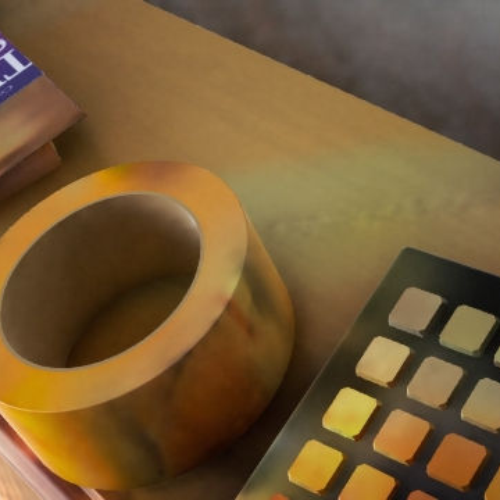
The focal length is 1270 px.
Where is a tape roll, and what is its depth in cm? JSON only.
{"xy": [240, 292], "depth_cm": 40.9}
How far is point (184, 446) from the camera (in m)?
0.418
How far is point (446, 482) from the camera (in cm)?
35.2
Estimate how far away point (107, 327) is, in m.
0.488
